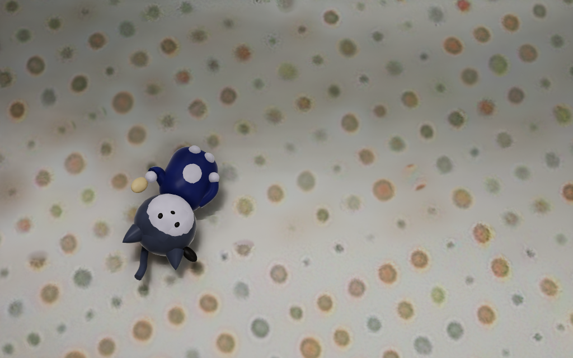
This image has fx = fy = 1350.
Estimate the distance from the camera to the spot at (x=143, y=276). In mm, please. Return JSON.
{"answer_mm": 564}
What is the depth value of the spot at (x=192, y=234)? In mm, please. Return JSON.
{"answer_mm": 568}
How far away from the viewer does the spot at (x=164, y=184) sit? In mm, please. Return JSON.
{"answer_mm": 574}
